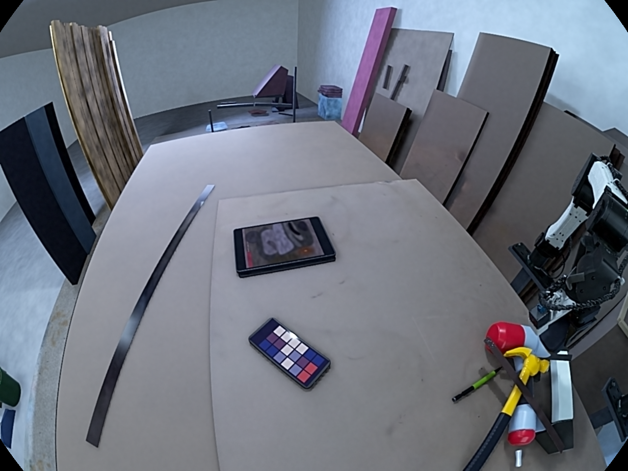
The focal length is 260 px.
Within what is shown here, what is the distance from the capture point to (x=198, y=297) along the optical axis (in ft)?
1.83

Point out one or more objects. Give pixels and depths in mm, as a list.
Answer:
- black phone (304, 370): 433 mm
- black tablet (264, 244): 673 mm
- long black straightedge (118, 363): 399 mm

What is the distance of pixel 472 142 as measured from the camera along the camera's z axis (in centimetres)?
135.3

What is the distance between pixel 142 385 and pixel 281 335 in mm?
322

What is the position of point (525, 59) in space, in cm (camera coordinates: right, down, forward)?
(121.3, -101.3, 87.0)

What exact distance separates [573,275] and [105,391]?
0.84 m

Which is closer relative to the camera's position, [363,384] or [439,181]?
[363,384]

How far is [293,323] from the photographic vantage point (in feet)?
1.70

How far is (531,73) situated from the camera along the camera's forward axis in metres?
0.86

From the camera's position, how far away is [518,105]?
100.1 centimetres

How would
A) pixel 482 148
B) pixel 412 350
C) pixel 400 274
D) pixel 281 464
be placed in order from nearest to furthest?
pixel 281 464 → pixel 412 350 → pixel 400 274 → pixel 482 148

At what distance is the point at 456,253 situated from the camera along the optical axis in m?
0.69

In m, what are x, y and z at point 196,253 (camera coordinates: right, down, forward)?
(-0.325, 0.050, 0.665)

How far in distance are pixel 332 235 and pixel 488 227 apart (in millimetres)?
1188

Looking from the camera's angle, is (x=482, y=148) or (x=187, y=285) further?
(x=482, y=148)

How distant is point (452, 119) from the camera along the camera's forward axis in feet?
4.91

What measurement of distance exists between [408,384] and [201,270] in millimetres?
552

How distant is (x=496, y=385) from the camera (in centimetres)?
38.8
